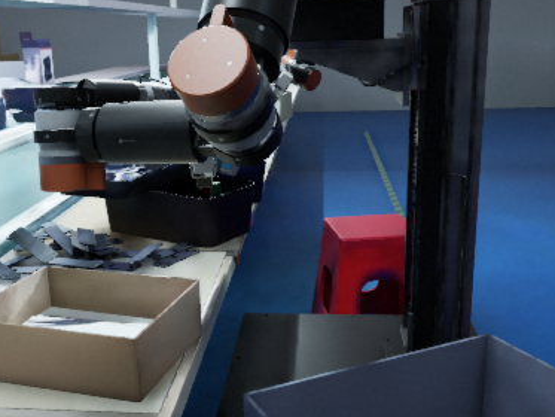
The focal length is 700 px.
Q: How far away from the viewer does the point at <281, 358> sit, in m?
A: about 1.55 m
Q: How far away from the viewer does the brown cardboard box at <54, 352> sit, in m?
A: about 0.67 m
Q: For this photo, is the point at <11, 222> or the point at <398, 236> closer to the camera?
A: the point at <11, 222>
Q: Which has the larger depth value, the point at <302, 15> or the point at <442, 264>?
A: the point at <442, 264>
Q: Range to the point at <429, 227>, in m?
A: about 1.38 m
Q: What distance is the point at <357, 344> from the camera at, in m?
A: about 1.61 m
